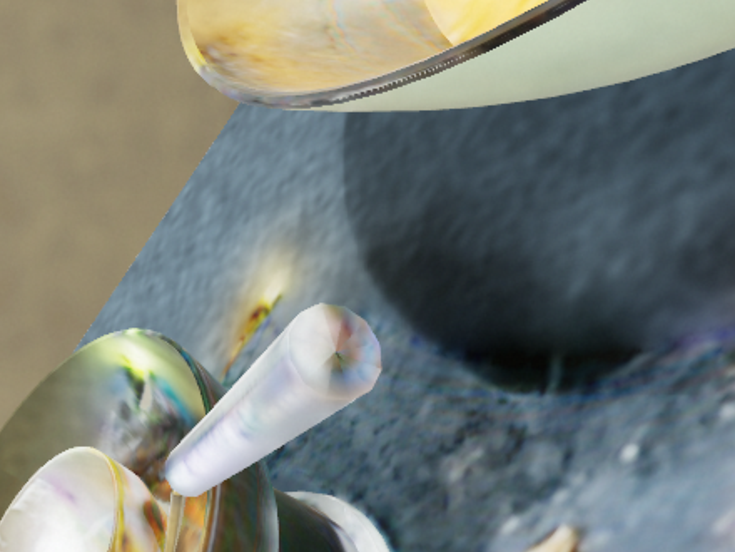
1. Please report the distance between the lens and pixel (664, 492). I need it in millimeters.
Roughly 420 mm.
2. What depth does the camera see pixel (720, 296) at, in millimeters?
About 447 mm from the camera.
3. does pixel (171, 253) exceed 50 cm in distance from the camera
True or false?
True
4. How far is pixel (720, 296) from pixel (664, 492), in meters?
Straight line: 0.076 m.
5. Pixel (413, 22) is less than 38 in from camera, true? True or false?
True
